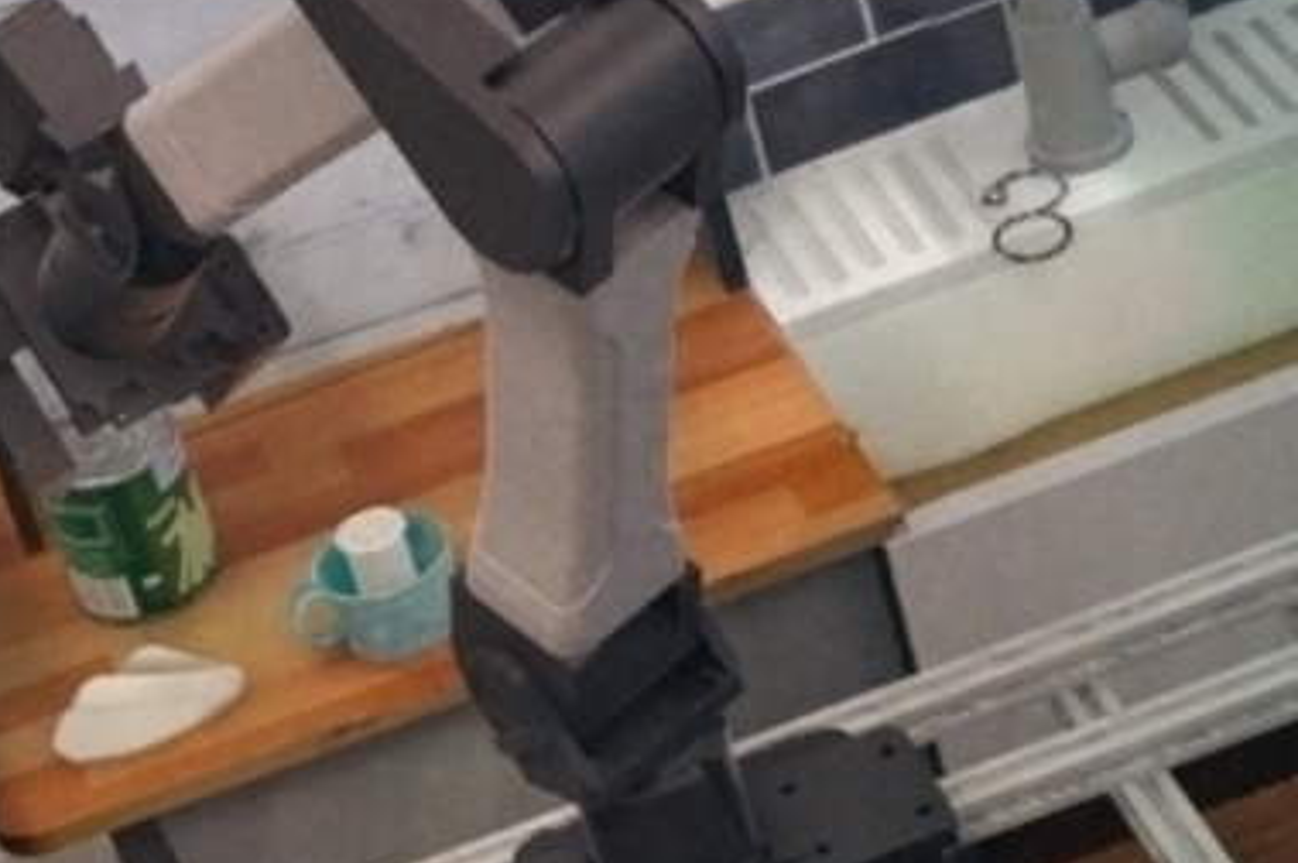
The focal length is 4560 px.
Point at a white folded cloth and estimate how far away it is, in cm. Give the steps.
Position in the image: (159, 676)
Opposite edges: (55, 745), (219, 663)
Size in the image = √((219 - 55)² + (745 - 663)²) = 183 px
Actual size ≈ 7.7 cm
Depth = focal length × actual size / size in the image = 4560 × 7.7 / 183 = 191.9 cm
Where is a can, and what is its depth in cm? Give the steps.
Position in the image: (138, 529)
Opposite edges: (58, 551), (201, 498)
Size in the image = √((201 - 58)² + (551 - 498)²) = 153 px
Actual size ≈ 6.5 cm
Depth = focal length × actual size / size in the image = 4560 × 6.5 / 153 = 193.7 cm
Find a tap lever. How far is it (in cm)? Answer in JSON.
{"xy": [1155, 15], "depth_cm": 202.7}
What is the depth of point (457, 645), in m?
1.659
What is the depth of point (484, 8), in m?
1.496
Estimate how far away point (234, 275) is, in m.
1.853
